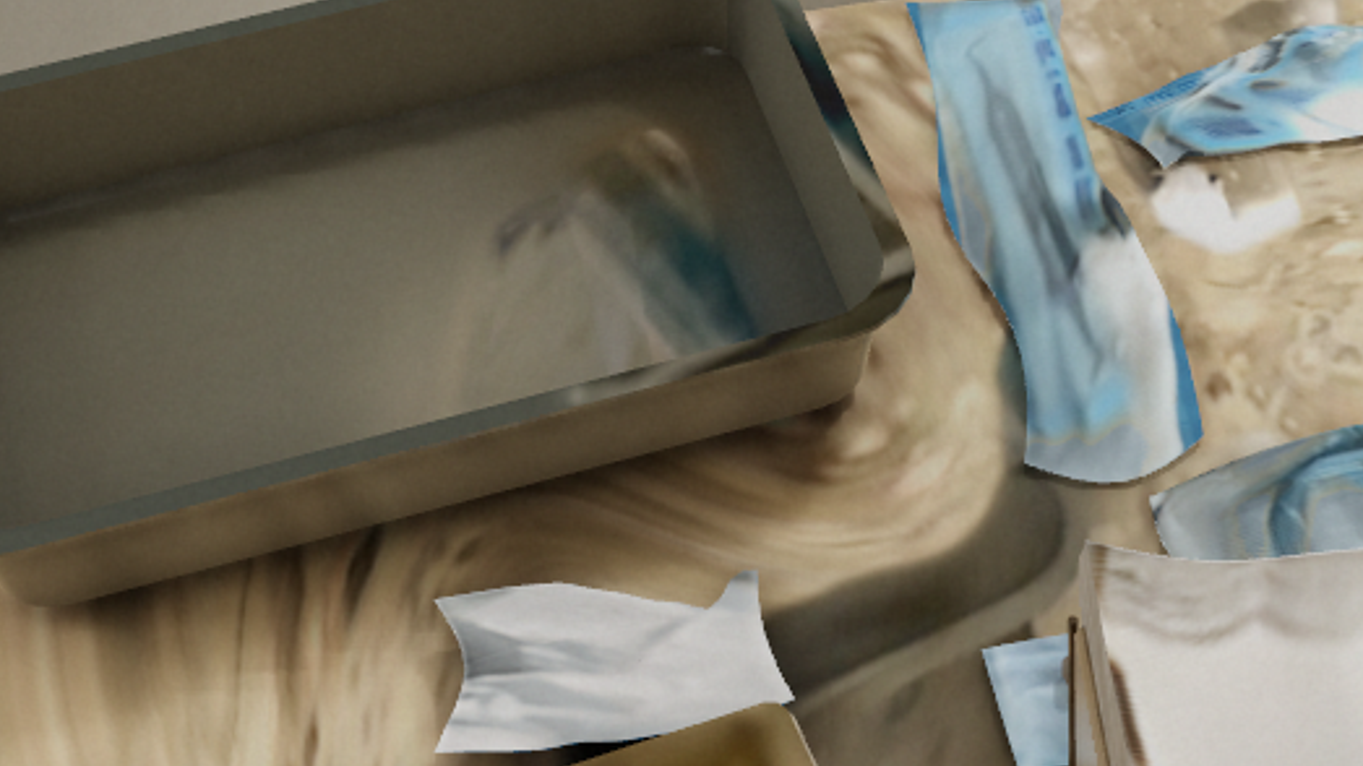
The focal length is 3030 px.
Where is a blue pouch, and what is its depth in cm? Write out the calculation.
Pixel: (1098, 384)
Edge pixels: (967, 258), (1122, 208)
Span in pixels = sqrt((1122 - 967)**2 + (258 - 208)**2) = 163 px
Real span ~ 5.8 cm
Distance = focal length * real span / span in pixels = 3030 * 5.8 / 163 = 107.8 cm
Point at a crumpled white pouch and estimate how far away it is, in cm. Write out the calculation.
Pixel: (522, 683)
Edge pixels: (464, 671), (771, 652)
Span in pixels = sqrt((771 - 464)**2 + (671 - 652)**2) = 308 px
Real span ~ 9.2 cm
Distance = focal length * real span / span in pixels = 3030 * 9.2 / 308 = 90.5 cm
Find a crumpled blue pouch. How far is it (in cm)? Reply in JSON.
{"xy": [1312, 92], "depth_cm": 106.8}
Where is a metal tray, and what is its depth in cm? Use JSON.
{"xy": [660, 110], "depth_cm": 109.0}
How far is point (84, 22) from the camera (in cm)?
265.6
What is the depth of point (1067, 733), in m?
0.894
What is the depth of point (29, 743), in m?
0.917
